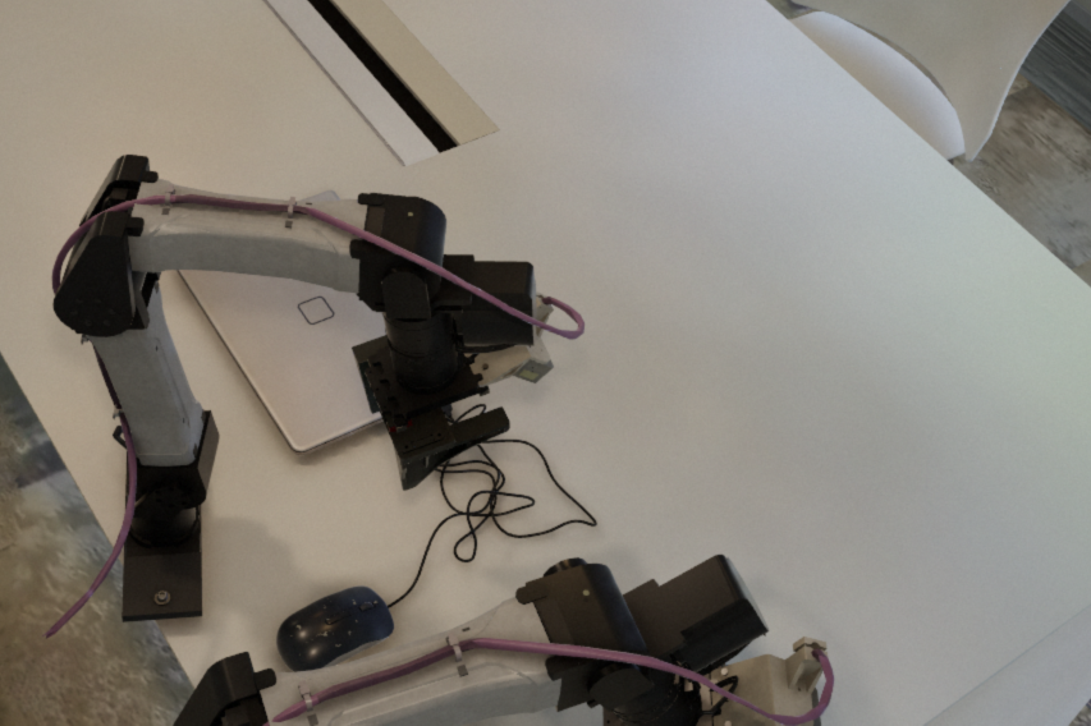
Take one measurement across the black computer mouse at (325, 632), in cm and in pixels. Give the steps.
Physical size ≈ 11.2 cm
Opposite edges: (280, 655), (385, 603)
Size in the image = √((385 - 280)² + (655 - 603)²) = 117 px
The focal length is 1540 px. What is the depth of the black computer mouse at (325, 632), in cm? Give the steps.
Depth = focal length × physical size / size in the image = 1540 × 11.2 / 117 = 147.4 cm
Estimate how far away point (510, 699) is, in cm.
96.8
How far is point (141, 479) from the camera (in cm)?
142.0
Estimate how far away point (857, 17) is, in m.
2.831
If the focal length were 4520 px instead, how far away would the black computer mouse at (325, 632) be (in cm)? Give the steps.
Depth = focal length × physical size / size in the image = 4520 × 11.2 / 117 = 432.7 cm
